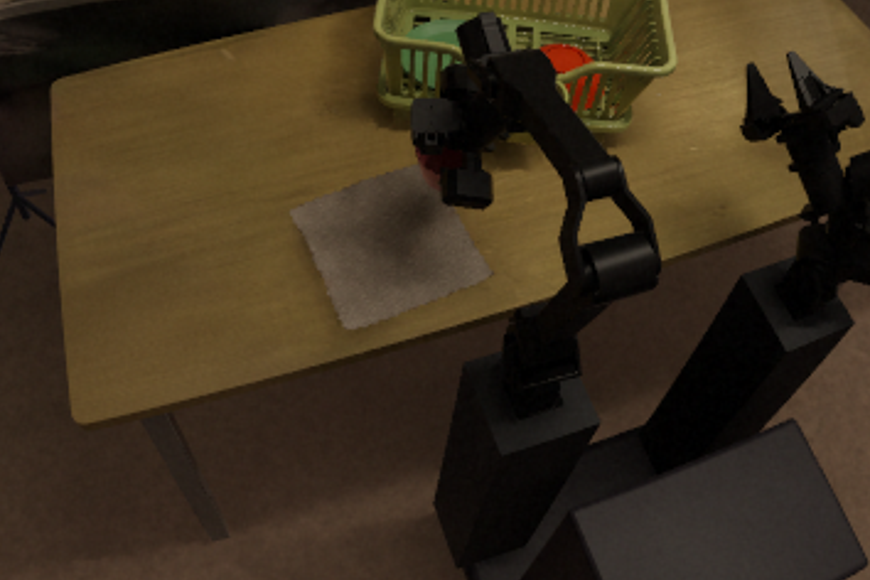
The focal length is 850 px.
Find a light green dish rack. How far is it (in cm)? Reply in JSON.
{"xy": [630, 13], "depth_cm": 134.2}
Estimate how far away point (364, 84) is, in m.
1.420
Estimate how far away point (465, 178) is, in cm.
101.4
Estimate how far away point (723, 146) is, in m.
1.316
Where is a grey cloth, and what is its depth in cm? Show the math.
Position in the image: (394, 244)
Endpoints: (322, 275), (456, 212)
Apparent size = √((456 − 322)² + (275 − 212)²) = 148 px
Actual size ≈ 22.2 cm
Depth = focal length × actual size / apparent size = 850 × 22.2 / 148 = 127.5 cm
